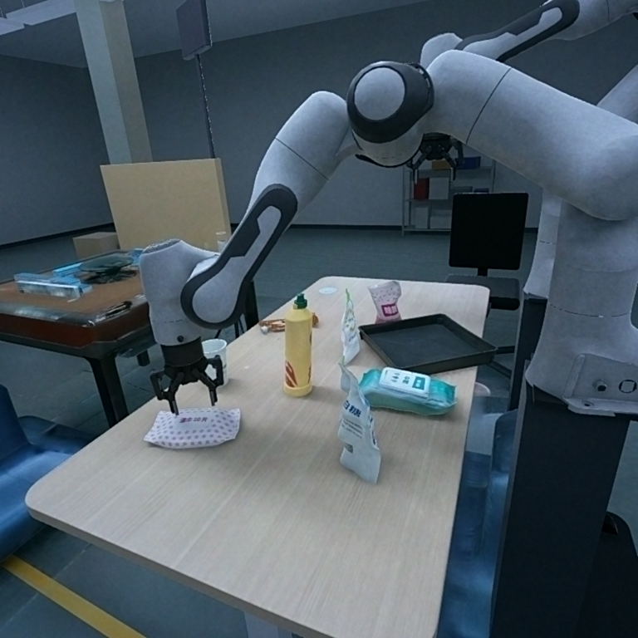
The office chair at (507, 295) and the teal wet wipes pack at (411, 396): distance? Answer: 166.3 centimetres.
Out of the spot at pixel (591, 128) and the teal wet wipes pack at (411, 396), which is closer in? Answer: The spot at pixel (591, 128).
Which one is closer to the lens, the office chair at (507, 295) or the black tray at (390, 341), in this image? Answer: The black tray.
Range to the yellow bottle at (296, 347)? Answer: 91.5 centimetres.
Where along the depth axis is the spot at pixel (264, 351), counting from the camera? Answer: 118.6 centimetres.
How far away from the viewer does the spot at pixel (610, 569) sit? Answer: 121.7 centimetres.
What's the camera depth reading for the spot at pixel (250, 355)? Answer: 116.6 centimetres.
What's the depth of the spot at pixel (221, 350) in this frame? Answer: 98.4 centimetres.
